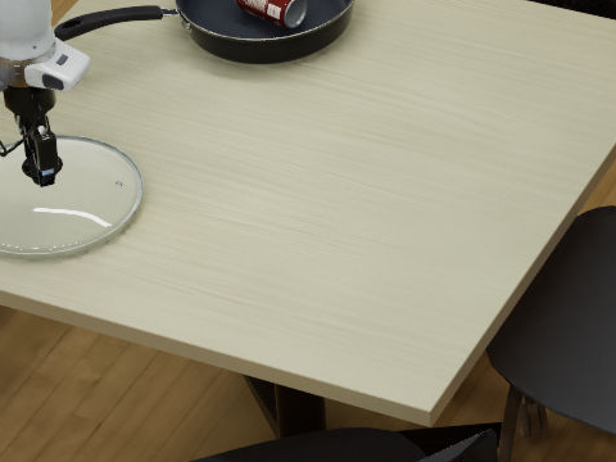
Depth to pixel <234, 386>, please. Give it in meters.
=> 5.17 m
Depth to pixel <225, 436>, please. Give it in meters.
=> 5.07 m
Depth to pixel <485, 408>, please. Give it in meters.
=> 5.08 m
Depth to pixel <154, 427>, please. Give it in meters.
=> 5.10 m
